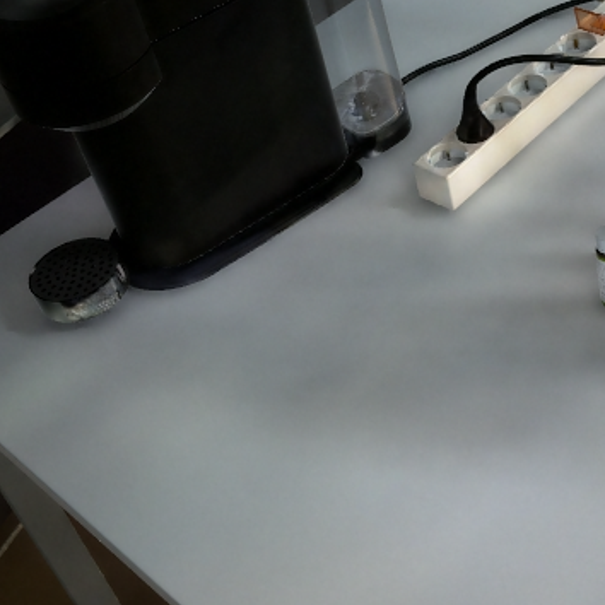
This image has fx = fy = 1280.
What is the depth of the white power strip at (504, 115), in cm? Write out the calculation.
Physical size: about 6.0 cm
Endpoints: (488, 98), (529, 143)
Size in the image = sqrt((529 - 488)^2 + (143 - 98)^2) = 61 px
Distance = focal length * physical size / size in the image = 1280 * 6.0 / 61 = 125.9 cm
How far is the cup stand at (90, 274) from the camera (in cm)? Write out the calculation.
Physical size: about 8.7 cm
Endpoints: (35, 302), (122, 258)
Size in the image = sqrt((122 - 35)^2 + (302 - 258)^2) = 97 px
Distance = focal length * physical size / size in the image = 1280 * 8.7 / 97 = 114.8 cm
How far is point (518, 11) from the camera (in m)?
1.457
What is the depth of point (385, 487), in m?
0.990
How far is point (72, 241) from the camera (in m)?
1.220
